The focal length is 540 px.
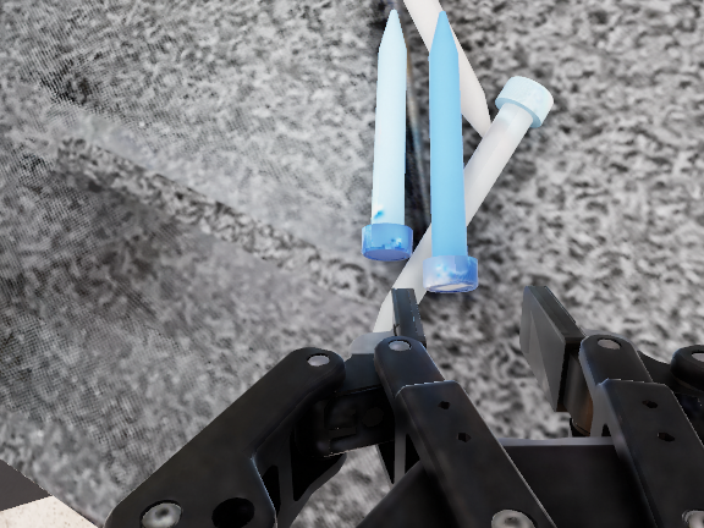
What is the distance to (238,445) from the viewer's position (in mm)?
90

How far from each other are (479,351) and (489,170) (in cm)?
7.5

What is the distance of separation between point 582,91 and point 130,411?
0.252m

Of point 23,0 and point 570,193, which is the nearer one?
point 570,193

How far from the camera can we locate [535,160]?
9.11 inches

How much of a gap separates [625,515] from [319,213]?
192mm

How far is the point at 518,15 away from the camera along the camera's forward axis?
24.5cm

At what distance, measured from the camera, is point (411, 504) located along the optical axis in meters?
0.081

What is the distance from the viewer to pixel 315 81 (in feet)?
0.868

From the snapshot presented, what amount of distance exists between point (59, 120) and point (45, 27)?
0.061m

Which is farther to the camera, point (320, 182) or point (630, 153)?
point (320, 182)

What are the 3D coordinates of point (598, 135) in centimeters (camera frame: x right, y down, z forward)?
(10.6, -5.5, 22.7)

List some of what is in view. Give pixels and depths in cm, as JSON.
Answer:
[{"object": "blue capped tube", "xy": [452, 229], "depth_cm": 21.0}]

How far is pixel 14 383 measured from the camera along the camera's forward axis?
274 millimetres

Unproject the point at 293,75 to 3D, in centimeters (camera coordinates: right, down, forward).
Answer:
(-2.9, -9.4, 26.8)

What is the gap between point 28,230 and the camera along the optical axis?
0.289 m

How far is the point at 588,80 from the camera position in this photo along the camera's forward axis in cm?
23.2

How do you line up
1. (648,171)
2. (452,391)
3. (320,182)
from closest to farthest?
(452,391), (648,171), (320,182)
